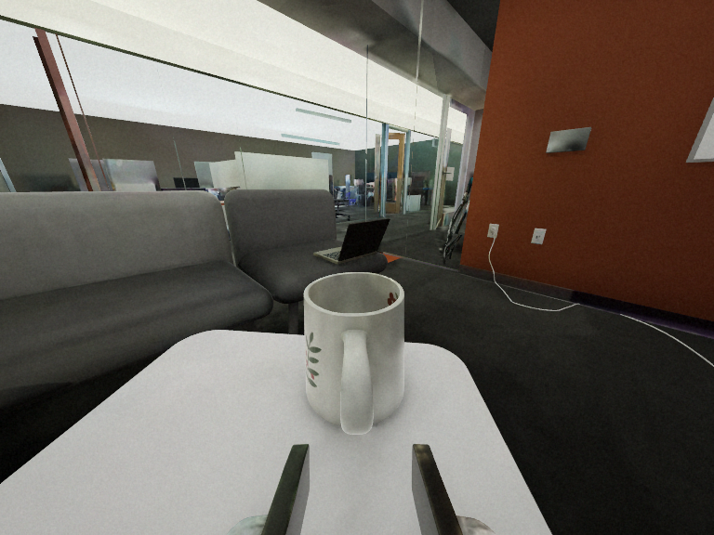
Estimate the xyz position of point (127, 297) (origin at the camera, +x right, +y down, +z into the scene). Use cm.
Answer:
(-76.8, 10.1, 78.3)

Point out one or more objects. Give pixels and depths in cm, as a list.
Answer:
- laptop (363,242): 116.2 cm
- white cup (349,395): 13.2 cm

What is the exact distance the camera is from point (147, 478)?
16.1 cm

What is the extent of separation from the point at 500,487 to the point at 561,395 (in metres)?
1.159

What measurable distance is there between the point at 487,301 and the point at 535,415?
958 mm

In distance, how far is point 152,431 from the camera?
0.192 meters

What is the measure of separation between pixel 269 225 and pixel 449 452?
4.597 ft

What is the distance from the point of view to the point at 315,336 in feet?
0.598

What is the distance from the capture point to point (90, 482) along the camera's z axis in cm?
15.9

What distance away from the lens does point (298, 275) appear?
1.031 meters

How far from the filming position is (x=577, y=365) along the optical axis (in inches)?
44.05

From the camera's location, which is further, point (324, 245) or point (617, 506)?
point (324, 245)

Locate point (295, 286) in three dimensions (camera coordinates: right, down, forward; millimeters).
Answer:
(-258, 80, 975)

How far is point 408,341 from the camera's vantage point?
1.295 m

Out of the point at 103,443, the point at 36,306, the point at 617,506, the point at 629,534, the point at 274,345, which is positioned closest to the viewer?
the point at 103,443

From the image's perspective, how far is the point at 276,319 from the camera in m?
1.504

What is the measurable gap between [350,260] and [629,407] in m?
1.267

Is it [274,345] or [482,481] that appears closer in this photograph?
[482,481]
